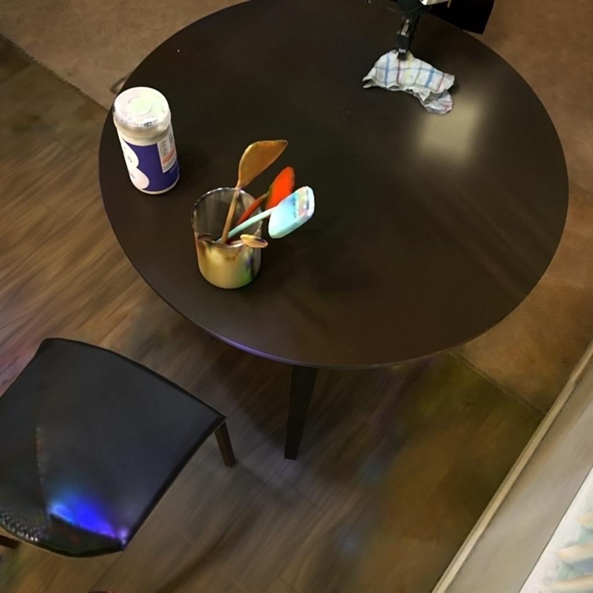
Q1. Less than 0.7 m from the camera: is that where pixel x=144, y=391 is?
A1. no

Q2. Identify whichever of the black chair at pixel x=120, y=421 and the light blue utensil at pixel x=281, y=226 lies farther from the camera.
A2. black chair

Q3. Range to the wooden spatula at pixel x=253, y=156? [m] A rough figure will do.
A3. 1.2

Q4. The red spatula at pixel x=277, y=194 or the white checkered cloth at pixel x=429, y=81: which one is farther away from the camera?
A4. white checkered cloth

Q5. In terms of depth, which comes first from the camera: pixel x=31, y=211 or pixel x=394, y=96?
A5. pixel x=394, y=96

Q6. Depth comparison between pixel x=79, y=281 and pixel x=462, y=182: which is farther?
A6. pixel x=79, y=281

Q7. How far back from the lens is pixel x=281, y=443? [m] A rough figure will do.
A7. 2.0

